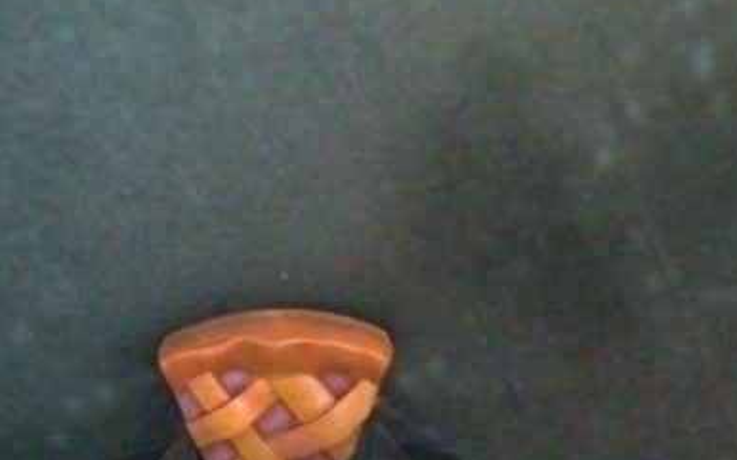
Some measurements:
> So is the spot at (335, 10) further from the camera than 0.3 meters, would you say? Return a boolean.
false
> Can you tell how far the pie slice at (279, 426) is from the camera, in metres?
0.155 meters
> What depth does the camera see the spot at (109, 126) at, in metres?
0.158 meters
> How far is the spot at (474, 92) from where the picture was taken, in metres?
0.172 meters
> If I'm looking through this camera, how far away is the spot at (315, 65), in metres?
0.163 meters
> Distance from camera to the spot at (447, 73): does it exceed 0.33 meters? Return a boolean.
false
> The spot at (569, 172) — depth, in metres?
0.181 meters
